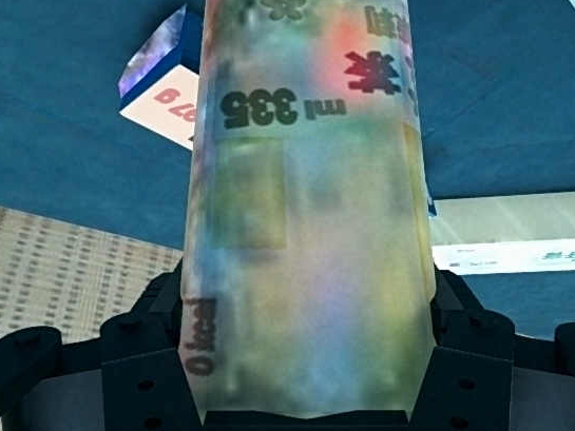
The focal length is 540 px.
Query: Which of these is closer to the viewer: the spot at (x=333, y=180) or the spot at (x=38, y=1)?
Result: spot at (x=333, y=180)
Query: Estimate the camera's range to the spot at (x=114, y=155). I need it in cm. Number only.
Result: 38.3
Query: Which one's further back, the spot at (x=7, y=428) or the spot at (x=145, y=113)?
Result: spot at (x=145, y=113)
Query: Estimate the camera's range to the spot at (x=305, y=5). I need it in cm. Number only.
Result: 13.4
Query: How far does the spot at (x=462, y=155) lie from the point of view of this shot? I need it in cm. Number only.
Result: 37.4
